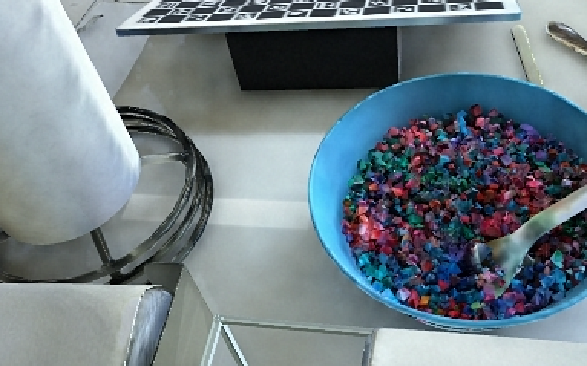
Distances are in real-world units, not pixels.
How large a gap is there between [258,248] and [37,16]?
0.196 m

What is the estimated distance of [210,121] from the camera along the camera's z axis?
19.75 inches

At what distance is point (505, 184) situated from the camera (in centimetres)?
36.5

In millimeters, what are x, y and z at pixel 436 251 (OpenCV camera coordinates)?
(79, 38, 347)

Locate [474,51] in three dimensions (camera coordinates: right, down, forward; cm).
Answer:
(14.9, -10.8, 50.6)

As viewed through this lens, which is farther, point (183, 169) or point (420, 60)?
point (420, 60)

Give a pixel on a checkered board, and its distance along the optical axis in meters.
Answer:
(342, 17), 0.449 meters

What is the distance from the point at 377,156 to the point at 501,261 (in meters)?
0.105

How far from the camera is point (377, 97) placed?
1.303 feet

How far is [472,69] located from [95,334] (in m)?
0.357

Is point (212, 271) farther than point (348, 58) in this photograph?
No

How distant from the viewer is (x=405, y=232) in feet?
1.179

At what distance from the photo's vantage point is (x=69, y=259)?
0.437 m

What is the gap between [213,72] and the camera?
540mm

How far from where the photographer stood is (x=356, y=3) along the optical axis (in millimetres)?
476

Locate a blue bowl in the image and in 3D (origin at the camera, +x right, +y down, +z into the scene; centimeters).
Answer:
(417, 97), at (8.1, -5.6, 40.5)

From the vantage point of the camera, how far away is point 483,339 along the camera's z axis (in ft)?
0.562

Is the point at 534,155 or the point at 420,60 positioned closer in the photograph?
the point at 534,155
